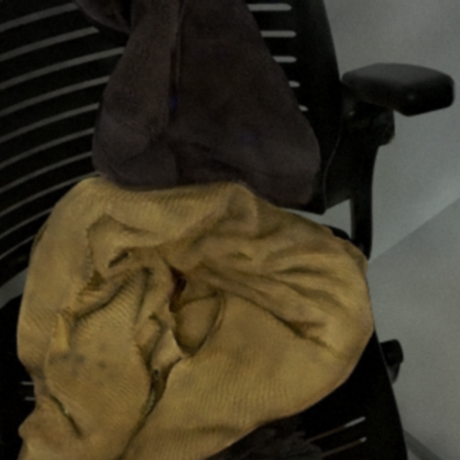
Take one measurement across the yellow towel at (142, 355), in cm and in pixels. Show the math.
Actual size ≈ 39.3 cm
Edge pixels: (17, 352), (357, 362)
Apparent size = √((357 − 17)² + (362 − 352)²) = 340 px
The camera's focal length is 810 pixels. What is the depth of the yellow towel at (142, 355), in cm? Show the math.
Depth = focal length × actual size / apparent size = 810 × 39.3 / 340 = 93.6 cm
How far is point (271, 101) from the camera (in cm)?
84.9
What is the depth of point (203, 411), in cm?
83.2
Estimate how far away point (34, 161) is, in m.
0.891
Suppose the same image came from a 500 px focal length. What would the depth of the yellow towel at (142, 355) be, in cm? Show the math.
Depth = focal length × actual size / apparent size = 500 × 39.3 / 340 = 57.8 cm
